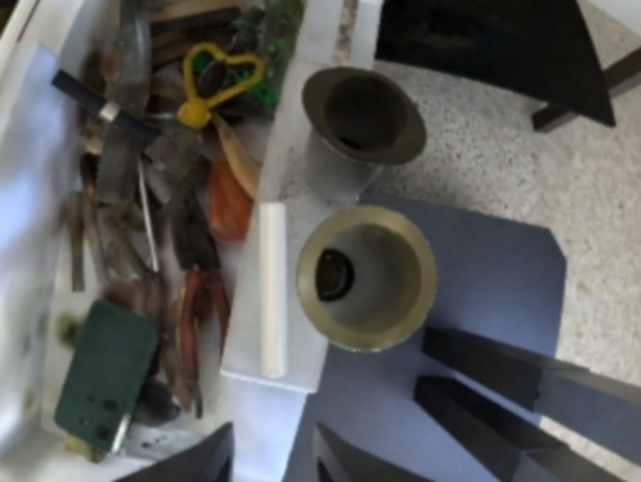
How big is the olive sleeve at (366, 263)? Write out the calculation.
Physical size: about 5.2 cm
Edge pixels: (366, 205), (366, 350)
Size in pixels = 350 - 205 = 145 px
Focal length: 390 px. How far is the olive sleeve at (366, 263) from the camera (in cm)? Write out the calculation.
Distance = focal length * physical size / size in pixels = 390 * 5.2 / 145 = 14.0 cm
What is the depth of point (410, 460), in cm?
67.0
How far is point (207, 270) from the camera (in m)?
0.381
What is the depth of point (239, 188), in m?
0.386
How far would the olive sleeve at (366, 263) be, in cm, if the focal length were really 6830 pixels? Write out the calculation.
Distance = focal length * physical size / size in pixels = 6830 * 5.2 / 145 = 244.9 cm
